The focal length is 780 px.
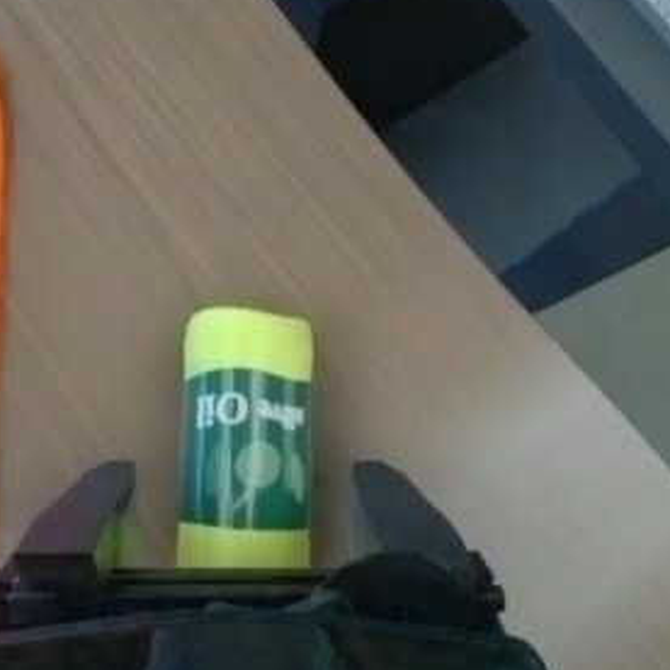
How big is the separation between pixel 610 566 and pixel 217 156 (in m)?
0.160

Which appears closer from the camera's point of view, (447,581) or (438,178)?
(447,581)

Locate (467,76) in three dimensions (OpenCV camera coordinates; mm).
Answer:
(145, -288, 864)

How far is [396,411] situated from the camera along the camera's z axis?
8.89 inches

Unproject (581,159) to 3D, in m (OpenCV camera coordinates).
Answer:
(0.267, -0.194, 0.872)

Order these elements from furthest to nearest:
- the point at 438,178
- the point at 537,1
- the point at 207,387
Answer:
the point at 438,178
the point at 537,1
the point at 207,387

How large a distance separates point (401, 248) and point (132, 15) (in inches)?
4.44

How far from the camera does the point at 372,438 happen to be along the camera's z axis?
0.735 ft

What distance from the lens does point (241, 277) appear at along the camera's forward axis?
22.7cm

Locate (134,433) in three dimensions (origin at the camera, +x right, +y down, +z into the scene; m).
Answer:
(-0.056, 0.027, 0.216)

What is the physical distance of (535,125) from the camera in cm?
87.2

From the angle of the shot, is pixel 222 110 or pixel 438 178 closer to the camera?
pixel 222 110

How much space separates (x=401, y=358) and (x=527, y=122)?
2.343 feet

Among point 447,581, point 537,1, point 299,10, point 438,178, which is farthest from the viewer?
point 438,178

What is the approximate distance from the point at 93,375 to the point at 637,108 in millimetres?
177

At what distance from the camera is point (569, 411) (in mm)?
232

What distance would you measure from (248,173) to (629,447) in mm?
134

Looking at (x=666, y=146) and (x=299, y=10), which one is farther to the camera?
(x=299, y=10)

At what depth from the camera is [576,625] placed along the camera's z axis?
223 mm

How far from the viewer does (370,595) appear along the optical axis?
0.466 feet

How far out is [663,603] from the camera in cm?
22.6

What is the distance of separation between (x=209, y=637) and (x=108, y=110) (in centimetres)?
16.4

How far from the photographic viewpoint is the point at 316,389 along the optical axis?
224 millimetres
